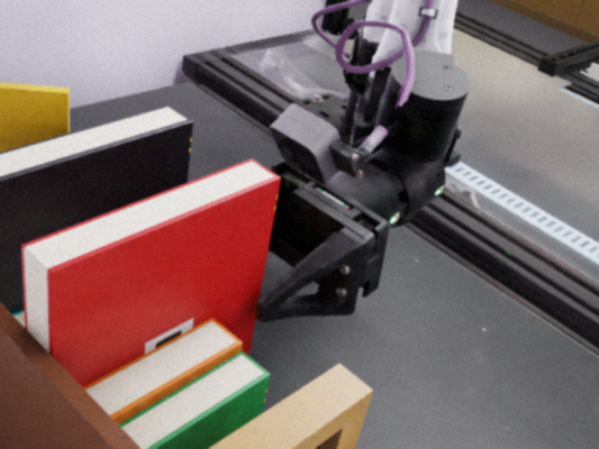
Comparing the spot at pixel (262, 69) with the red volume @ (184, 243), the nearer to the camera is the red volume @ (184, 243).
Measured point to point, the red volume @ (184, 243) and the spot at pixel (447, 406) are 31.4 cm apart.
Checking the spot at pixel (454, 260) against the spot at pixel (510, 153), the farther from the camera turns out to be the spot at pixel (510, 153).
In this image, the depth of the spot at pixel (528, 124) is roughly 110.4 cm.
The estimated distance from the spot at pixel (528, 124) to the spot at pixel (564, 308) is 40.3 cm.
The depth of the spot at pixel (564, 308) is 77.8 cm.
